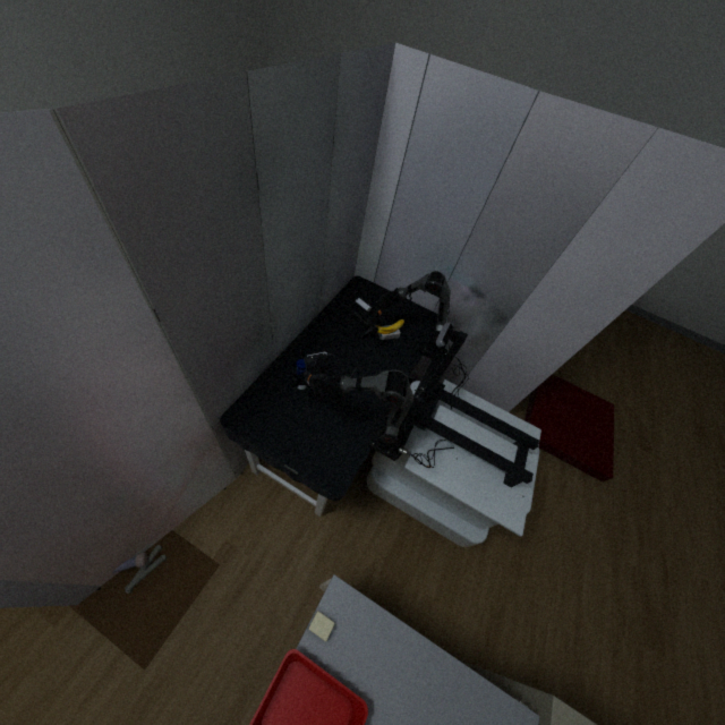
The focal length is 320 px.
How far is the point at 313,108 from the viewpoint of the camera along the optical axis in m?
0.937

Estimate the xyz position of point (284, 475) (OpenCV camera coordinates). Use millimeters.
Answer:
(-472, 685, 1935)

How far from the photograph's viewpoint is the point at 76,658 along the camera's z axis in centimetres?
135.6

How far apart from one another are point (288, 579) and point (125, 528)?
80.5 cm

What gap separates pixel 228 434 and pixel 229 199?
0.934 meters

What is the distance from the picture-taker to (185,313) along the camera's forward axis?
2.843 feet

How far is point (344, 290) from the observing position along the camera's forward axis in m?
1.894

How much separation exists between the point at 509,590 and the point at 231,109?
7.833 feet

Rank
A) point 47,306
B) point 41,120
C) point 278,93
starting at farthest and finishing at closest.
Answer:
point 278,93 → point 47,306 → point 41,120

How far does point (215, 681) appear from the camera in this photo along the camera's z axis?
4.540ft

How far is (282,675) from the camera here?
0.894 metres

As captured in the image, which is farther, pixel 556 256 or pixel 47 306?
pixel 556 256

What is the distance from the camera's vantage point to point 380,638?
986 mm

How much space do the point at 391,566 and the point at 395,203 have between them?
1916 mm

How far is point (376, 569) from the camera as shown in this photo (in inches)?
67.98

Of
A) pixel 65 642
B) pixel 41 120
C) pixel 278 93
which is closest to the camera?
pixel 41 120

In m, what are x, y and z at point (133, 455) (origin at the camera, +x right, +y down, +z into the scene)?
(-0.761, 0.310, 1.056)

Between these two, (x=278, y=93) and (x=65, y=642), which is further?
(x=65, y=642)

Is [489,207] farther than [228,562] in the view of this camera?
No

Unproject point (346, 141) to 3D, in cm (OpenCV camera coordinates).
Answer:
(-6.1, -82.2, 118.2)

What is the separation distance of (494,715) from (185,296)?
147.5cm

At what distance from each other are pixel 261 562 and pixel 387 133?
2.153 metres

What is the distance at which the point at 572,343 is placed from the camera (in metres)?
1.744
